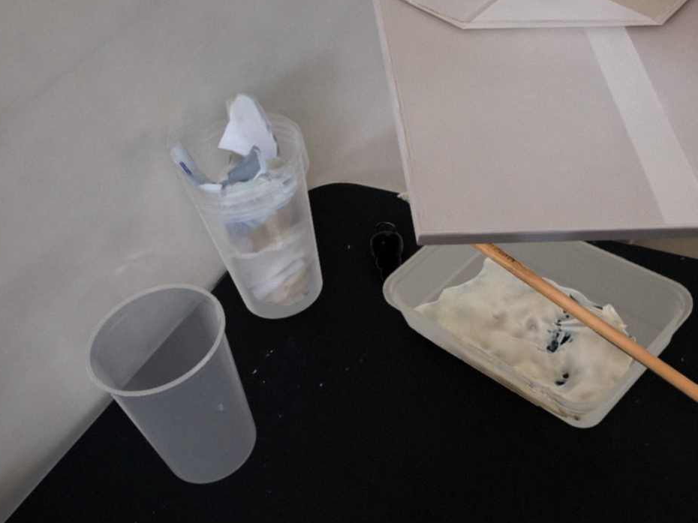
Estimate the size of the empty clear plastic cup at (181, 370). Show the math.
True span: about 12.5 cm
Endpoints: (121, 302), (252, 450)
Span in pixels = sqrt((252 - 121)^2 + (450 - 302)^2) = 198 px
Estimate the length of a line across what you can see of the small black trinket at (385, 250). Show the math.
True span: about 2.4 cm
Endpoints: (373, 255), (402, 244)
Span in pixels = sqrt((402 - 373)^2 + (255 - 244)^2) = 31 px
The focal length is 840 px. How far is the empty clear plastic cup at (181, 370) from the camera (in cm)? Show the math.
Depth = focal length * true span / span in pixels = 840 * 12.5 / 198 = 53.0 cm
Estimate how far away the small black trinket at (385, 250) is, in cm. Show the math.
Depth = focal length * true span / span in pixels = 840 * 2.4 / 31 = 65.0 cm
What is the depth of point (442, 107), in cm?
37.1
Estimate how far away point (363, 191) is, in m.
0.73
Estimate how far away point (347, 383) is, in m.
0.57
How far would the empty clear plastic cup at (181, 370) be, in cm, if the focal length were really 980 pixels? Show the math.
Depth = focal length * true span / span in pixels = 980 * 12.5 / 198 = 61.9 cm
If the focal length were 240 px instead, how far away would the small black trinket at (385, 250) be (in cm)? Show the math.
Depth = focal length * true span / span in pixels = 240 * 2.4 / 31 = 18.6 cm
